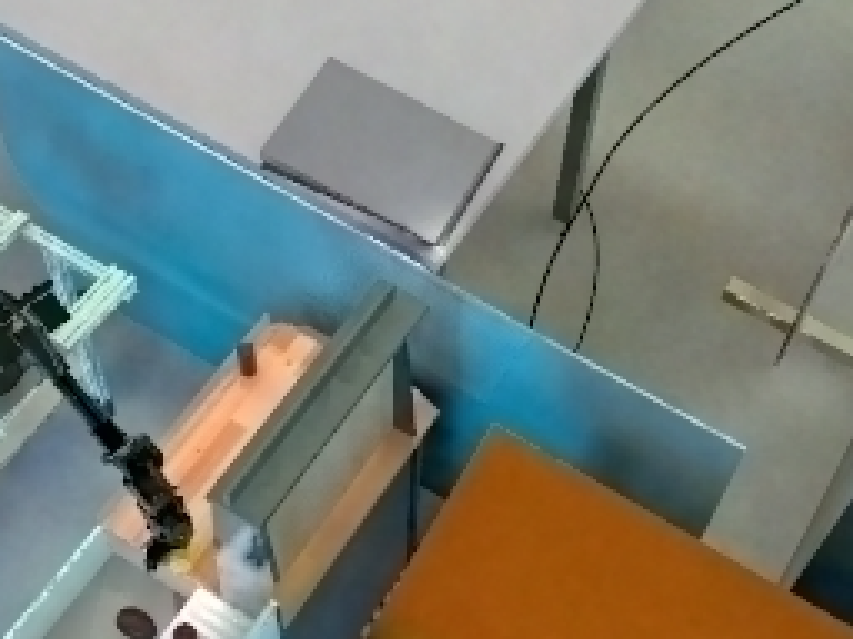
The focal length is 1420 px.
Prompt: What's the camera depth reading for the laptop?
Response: Depth: 2.09 metres.

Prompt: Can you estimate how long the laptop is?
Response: Roughly 0.31 metres at its longest.

